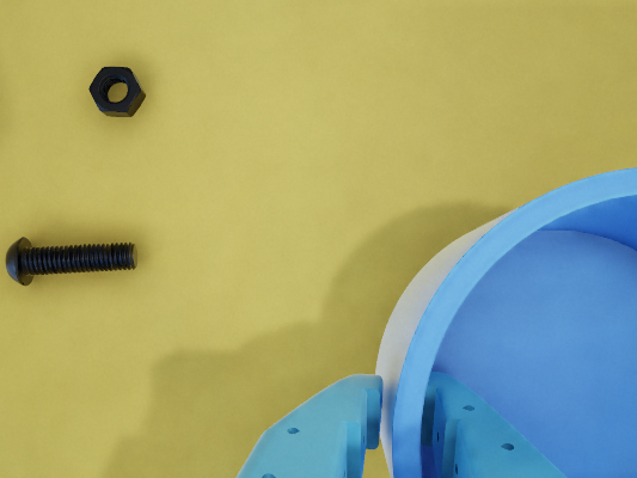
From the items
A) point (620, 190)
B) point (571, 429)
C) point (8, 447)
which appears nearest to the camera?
point (620, 190)

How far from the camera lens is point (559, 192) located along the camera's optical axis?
0.308ft

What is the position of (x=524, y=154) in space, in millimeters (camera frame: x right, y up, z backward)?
(61, 25, -191)

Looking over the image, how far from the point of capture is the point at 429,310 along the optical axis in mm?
93

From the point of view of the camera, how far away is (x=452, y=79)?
0.636 feet

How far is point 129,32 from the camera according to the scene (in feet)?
0.648

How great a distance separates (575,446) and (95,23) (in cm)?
17.5

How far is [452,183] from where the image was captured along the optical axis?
0.191 metres

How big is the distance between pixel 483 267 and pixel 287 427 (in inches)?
1.41

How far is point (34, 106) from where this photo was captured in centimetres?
19.6

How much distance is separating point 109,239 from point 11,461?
6.8 cm

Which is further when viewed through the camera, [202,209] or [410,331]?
[202,209]

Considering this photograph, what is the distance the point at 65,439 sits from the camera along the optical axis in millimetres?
188

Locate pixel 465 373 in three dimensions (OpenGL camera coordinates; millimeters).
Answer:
(32, -29, -141)

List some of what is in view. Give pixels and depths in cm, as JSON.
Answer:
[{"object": "black nut", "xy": [130, 104], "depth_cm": 18.9}, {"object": "black bolt", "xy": [35, 262], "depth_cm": 18.2}]

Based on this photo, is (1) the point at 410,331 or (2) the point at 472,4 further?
(2) the point at 472,4

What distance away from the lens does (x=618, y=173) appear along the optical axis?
0.094m

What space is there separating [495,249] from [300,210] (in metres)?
0.103
